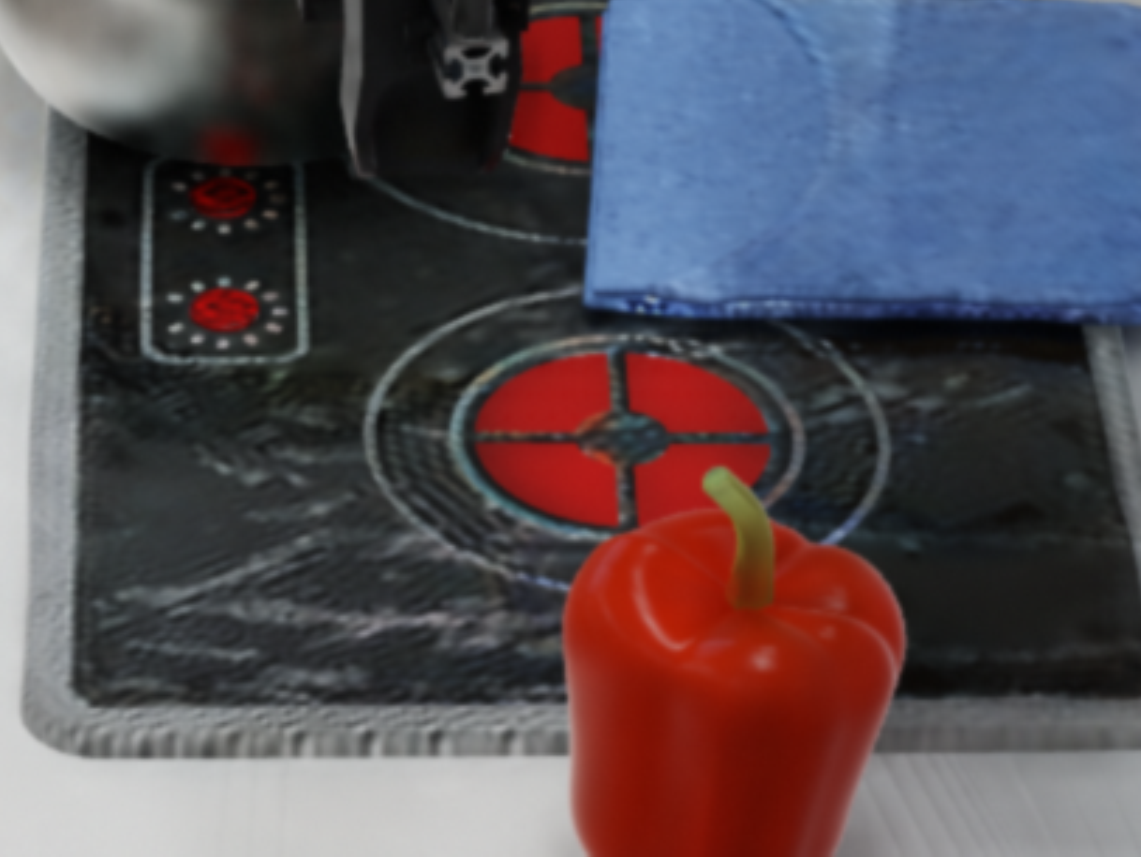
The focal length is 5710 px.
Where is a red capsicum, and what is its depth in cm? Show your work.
Location: (709, 656)
Opposite edges: (564, 661), (901, 661)
Size in the image = 901 - 564 = 337 px
Real size ~ 5.1 cm
Depth = focal length * real size / size in the image = 5710 * 5.1 / 337 = 86.4 cm
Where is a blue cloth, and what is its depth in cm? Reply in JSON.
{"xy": [805, 144], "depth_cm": 106.1}
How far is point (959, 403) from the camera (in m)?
1.003
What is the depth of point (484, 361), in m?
1.008
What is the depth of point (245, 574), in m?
0.954
